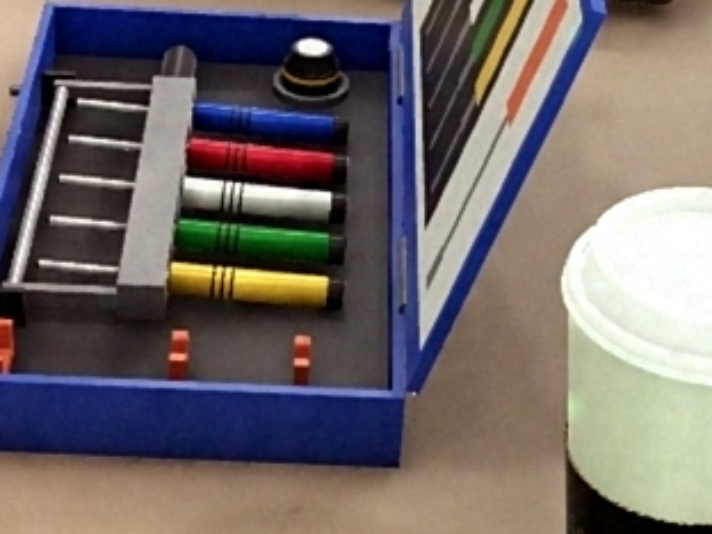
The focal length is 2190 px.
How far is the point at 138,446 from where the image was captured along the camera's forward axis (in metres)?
0.873

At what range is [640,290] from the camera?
0.689m

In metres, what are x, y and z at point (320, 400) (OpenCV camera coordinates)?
(-0.014, 0.052, 0.859)

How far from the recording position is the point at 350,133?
107.4 centimetres

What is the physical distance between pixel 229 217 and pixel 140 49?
6.03 inches

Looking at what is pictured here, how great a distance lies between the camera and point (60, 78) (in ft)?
3.516

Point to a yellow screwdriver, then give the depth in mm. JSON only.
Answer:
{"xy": [238, 279], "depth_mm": 942}

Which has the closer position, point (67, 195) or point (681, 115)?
point (67, 195)

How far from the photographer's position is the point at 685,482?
71.2 cm

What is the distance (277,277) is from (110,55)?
230 mm

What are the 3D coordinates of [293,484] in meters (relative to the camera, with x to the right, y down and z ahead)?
(-0.025, 0.085, 0.869)

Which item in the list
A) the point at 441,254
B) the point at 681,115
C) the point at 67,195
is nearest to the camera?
the point at 441,254

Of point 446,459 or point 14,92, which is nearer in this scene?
point 446,459

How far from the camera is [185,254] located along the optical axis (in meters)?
0.982

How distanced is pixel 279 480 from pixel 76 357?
10.7cm

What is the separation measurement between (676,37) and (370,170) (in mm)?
236

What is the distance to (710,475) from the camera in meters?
0.709

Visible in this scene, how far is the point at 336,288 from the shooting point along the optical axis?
3.099ft
